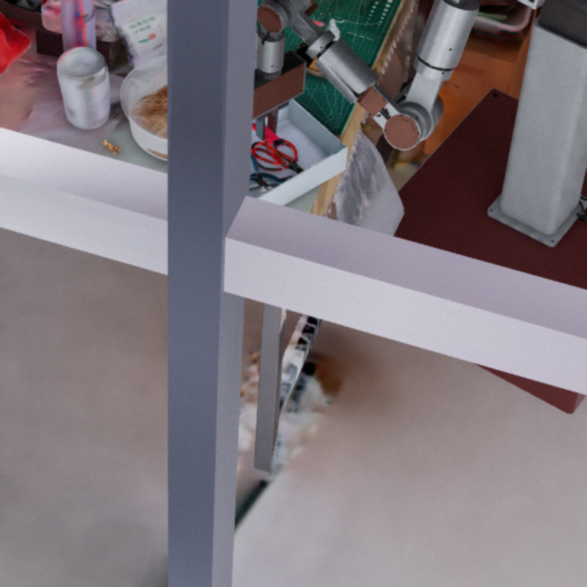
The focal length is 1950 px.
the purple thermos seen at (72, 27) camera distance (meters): 3.91
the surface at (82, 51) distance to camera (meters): 3.89
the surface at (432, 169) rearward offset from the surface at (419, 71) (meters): 0.91
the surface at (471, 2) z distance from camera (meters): 3.57
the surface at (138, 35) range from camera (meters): 4.01
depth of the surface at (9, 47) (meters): 3.97
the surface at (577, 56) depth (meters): 3.99
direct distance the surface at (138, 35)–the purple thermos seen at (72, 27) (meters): 0.16
